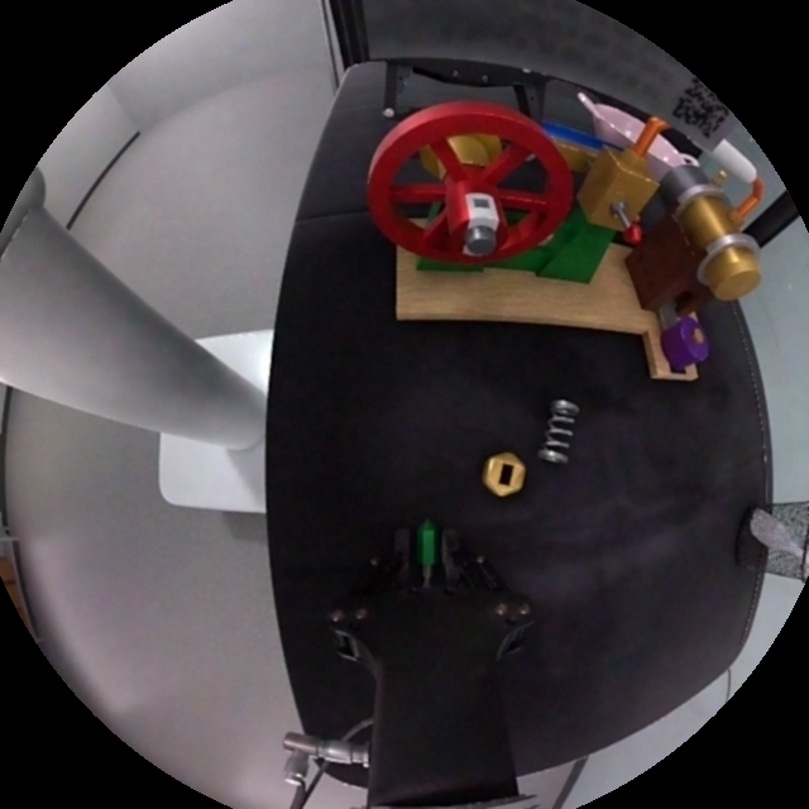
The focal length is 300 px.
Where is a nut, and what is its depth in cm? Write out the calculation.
Location: (517, 478)
Edges: (498, 495), (509, 452)
Size in the image = sqrt((509 - 498)^2 + (495 - 452)^2) = 44 px
Actual size ≈ 2.8 cm
Distance from the camera = focal length * actual size / size in the image = 300 * 2.8 / 44 = 19.1 cm
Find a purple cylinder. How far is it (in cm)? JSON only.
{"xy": [692, 348], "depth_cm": 16.4}
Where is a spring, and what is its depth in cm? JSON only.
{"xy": [558, 406], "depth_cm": 18.3}
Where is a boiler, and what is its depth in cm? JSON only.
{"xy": [723, 285], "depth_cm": 11.5}
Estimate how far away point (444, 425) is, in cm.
20.0
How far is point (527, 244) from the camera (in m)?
0.14
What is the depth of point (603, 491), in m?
0.19
